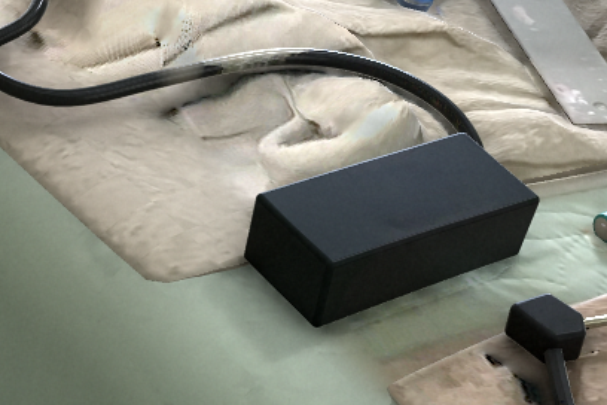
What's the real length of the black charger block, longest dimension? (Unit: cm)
12.8 cm.
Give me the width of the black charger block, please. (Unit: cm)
6.2 cm.
